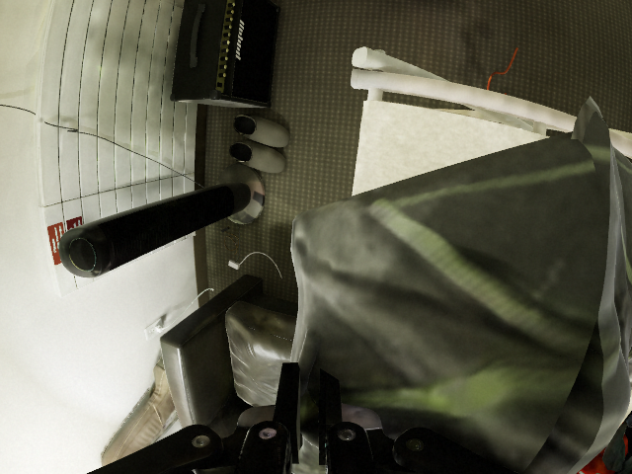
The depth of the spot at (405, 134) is 18.5 cm.
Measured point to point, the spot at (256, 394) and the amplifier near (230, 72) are 130.8 cm apart.
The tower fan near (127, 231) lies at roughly 71.1 cm from the camera.
